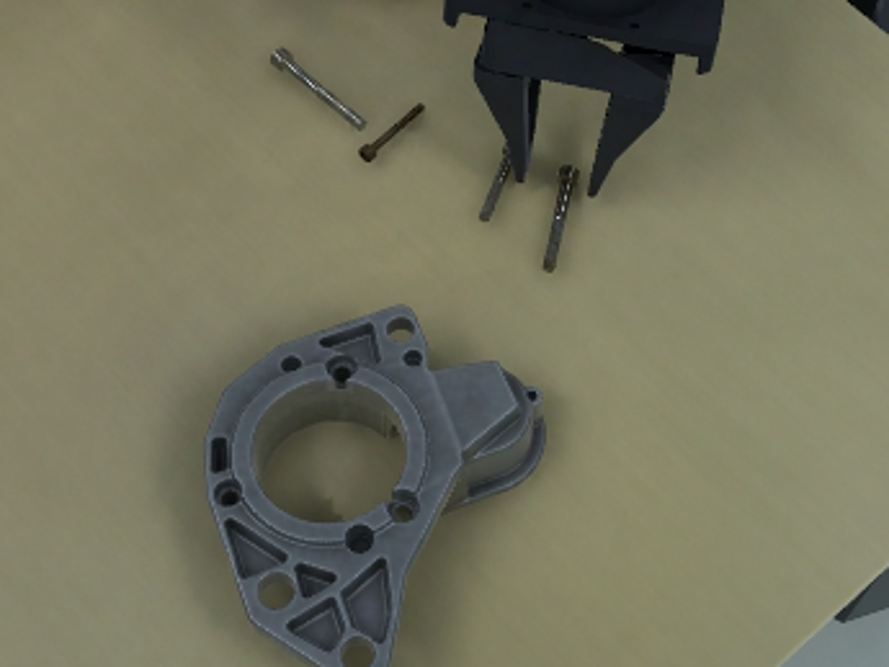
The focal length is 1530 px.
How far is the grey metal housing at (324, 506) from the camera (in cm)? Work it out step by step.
Real size ~ 11.3 cm
Edges: (247, 618), (427, 361)
Apparent size = sqrt((427 - 247)**2 + (618 - 361)**2) = 314 px
Distance = focal length * real size / apparent size = 1530 * 11.3 / 314 = 55.1 cm
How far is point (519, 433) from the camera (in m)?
0.56
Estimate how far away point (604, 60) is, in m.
0.57
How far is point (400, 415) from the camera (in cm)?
55.5
